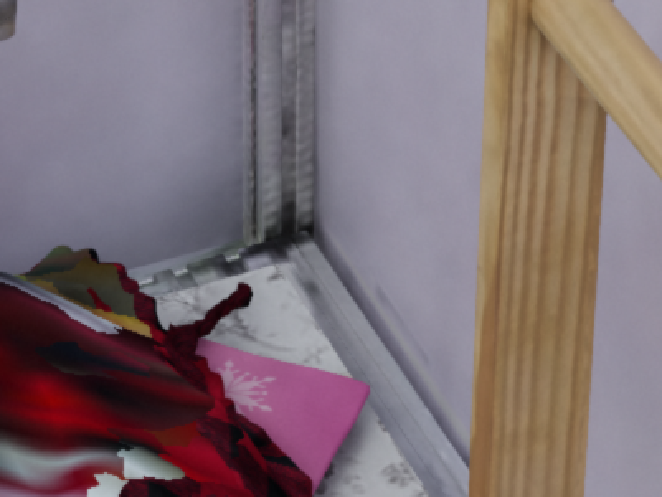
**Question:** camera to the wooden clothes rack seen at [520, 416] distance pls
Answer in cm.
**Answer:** 212

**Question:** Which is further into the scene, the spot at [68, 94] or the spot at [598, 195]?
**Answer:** spot at [68, 94]

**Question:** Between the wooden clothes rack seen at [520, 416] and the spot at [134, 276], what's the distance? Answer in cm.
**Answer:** 68

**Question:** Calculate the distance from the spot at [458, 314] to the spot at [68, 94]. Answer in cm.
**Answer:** 25

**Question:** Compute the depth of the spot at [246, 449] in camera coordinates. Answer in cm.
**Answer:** 251

